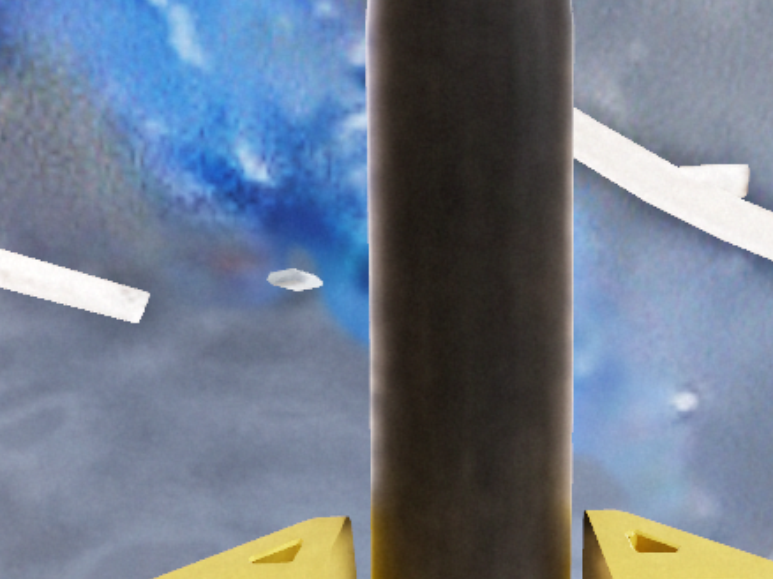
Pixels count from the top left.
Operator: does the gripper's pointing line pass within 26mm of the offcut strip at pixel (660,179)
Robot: no
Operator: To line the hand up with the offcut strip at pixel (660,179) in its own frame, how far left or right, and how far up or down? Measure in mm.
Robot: right by 42, up by 30
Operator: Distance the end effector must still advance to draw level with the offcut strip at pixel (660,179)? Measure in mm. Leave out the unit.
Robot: 69
